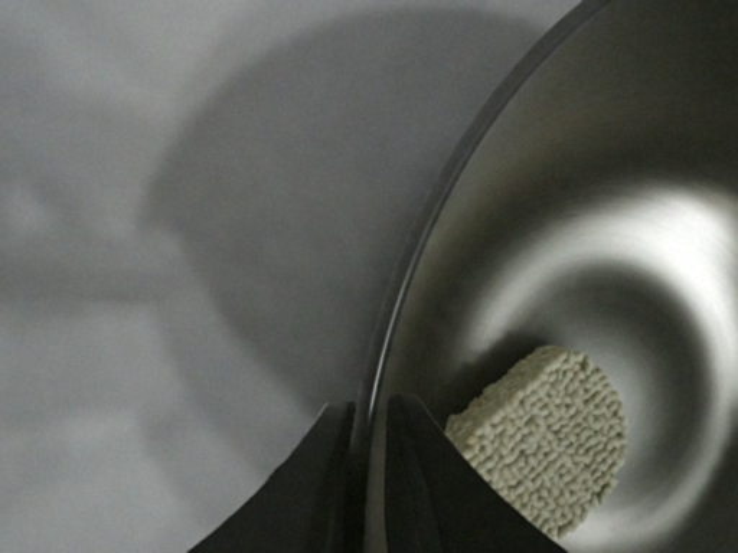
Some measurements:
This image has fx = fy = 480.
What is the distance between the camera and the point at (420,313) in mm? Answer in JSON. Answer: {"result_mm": 146}
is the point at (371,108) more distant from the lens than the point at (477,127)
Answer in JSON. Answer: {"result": true}
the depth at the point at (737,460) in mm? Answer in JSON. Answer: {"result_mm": 182}
